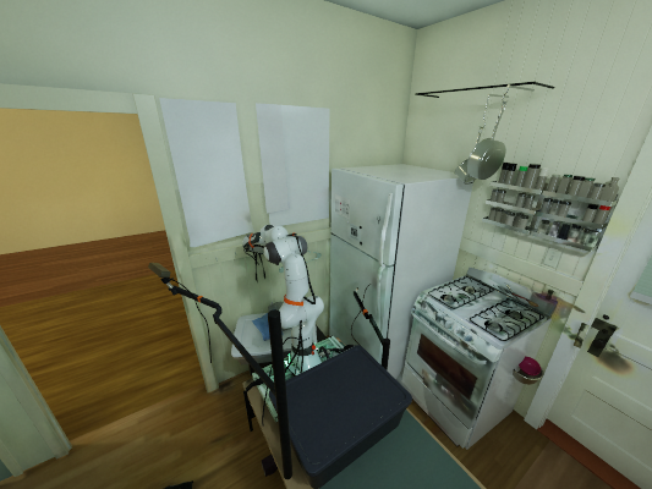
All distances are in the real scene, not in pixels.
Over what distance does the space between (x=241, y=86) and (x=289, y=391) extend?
65.96 inches

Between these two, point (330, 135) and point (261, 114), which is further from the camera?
point (330, 135)

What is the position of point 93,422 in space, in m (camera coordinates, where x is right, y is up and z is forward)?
(-1.639, -1.269, 2.055)

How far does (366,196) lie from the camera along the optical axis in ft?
5.782

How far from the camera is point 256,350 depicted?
1.856 meters

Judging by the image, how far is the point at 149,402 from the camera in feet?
7.150

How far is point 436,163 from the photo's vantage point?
217.9 cm

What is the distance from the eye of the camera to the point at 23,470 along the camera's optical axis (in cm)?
179.2

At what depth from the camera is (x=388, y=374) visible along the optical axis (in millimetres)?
1248

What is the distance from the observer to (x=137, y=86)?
1423mm

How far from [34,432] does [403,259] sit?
2.469 metres

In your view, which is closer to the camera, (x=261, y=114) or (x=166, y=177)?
(x=166, y=177)

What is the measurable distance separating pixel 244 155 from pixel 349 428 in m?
1.601

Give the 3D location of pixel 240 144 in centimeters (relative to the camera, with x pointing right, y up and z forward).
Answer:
(-52.4, 62.6, 174.2)

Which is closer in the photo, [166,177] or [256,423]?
[166,177]

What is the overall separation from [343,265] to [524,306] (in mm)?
1282

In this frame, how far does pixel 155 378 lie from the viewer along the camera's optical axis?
2384 mm
